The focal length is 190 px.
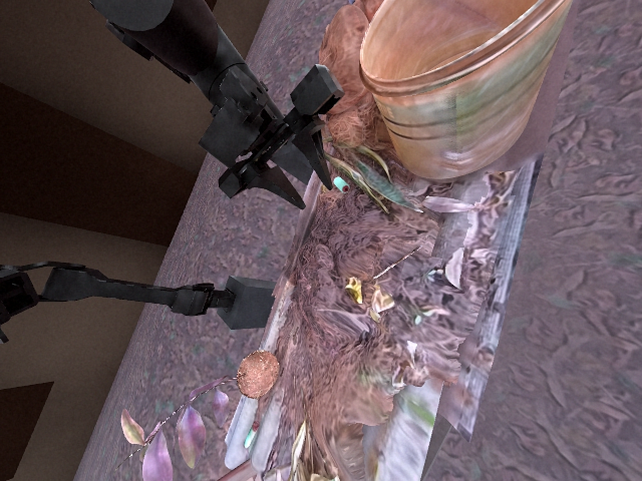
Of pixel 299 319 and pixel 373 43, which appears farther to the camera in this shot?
pixel 299 319

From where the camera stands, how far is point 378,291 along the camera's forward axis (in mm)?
304

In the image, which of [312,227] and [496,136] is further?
[312,227]

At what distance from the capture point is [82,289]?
1.446 feet

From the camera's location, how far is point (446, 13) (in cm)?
24.9

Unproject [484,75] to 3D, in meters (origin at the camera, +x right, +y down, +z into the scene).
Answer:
(0.143, -0.145, 0.166)

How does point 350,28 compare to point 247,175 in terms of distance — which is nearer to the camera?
point 247,175

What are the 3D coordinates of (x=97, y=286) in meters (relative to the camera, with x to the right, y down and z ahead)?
(-0.537, 0.110, 0.454)

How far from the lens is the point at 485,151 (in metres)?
0.251

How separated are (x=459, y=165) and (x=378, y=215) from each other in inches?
5.27

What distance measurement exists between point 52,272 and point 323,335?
618mm

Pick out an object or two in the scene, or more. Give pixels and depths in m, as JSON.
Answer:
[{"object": "curved snake plant leaf", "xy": [381, 162], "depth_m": 0.362}, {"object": "narrow snake plant leaf", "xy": [339, 166], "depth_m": 0.428}]

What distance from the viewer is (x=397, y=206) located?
32.3cm

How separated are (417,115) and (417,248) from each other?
0.177 meters

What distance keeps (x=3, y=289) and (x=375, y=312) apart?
52.7cm

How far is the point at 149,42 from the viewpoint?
0.126 m

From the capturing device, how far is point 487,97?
0.184m

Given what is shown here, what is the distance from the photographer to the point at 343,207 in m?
0.387
